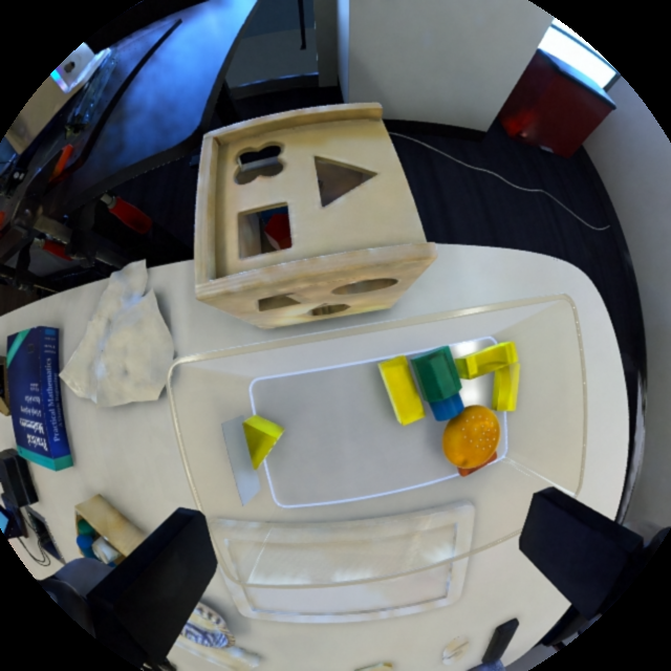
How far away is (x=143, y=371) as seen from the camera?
0.858ft

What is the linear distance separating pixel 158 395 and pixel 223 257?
0.215 m

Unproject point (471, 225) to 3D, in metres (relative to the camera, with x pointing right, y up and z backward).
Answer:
(0.640, 0.516, -1.072)

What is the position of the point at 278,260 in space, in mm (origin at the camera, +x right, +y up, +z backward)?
(-33, 44, -149)

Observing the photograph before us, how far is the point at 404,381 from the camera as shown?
245 millimetres

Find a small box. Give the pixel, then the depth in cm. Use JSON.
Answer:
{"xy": [118, 536], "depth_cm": 21.0}

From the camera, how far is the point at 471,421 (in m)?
0.230

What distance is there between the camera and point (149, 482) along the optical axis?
0.260 m

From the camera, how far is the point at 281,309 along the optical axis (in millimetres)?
200

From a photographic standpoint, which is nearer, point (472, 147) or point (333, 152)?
point (333, 152)

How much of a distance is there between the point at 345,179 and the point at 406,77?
114.4 cm

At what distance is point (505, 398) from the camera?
0.252 meters

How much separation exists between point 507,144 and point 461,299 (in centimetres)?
173.9

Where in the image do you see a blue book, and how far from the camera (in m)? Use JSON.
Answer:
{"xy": [41, 365], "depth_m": 0.236}

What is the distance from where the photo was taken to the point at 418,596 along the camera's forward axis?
0.769ft

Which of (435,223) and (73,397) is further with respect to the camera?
(435,223)

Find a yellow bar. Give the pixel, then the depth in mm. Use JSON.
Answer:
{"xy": [403, 398], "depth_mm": 244}

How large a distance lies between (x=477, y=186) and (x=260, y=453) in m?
1.480

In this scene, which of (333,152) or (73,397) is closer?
(333,152)

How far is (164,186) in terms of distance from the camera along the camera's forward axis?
111.8 cm

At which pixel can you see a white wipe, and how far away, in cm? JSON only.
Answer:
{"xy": [109, 346], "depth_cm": 25.2}

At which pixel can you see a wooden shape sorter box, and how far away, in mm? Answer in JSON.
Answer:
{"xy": [347, 220], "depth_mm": 150}
